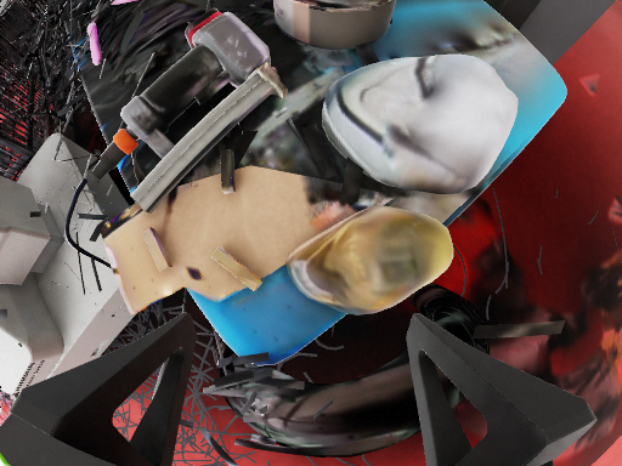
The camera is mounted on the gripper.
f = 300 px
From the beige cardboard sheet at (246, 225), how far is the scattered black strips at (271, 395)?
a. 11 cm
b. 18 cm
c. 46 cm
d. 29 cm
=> b
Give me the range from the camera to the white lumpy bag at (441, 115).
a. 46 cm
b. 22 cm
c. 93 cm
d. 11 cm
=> b
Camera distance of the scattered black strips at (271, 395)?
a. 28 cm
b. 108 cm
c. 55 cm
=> a
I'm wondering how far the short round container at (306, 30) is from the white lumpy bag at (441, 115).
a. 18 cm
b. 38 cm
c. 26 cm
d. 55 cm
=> a
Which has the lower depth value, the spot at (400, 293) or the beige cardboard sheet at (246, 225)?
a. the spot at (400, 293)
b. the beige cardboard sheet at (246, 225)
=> a
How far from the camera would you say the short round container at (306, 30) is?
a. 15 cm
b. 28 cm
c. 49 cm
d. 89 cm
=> b
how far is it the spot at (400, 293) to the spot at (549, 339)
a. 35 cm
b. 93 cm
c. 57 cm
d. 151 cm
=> b
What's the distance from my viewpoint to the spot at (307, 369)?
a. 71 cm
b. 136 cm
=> a
